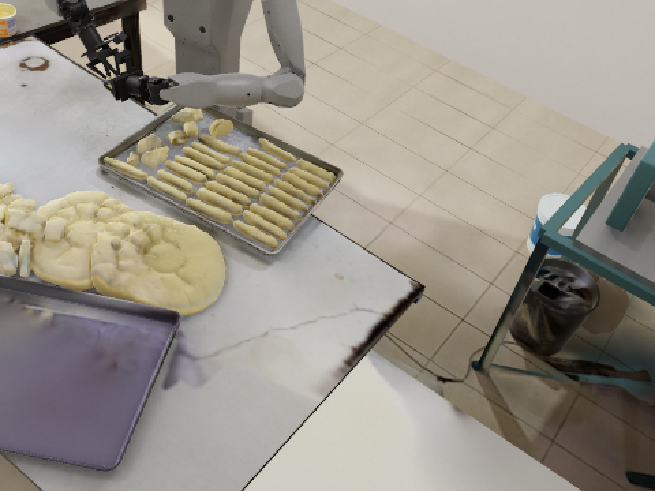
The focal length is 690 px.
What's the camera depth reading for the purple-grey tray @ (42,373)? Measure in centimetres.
Maybe 166 centimeters.
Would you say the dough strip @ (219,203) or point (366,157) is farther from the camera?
The farther one is point (366,157).
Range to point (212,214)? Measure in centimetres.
Estimated at 205 centimeters.
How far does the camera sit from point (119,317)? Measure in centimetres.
179 centimeters.
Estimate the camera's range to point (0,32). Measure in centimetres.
Estimated at 259 centimeters.
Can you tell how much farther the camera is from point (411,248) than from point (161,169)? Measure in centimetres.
About 129 centimeters.
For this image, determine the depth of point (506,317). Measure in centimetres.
I'd say 270 centimeters.
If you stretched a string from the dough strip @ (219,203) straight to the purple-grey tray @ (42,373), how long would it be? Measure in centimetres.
I'd say 69 centimeters.
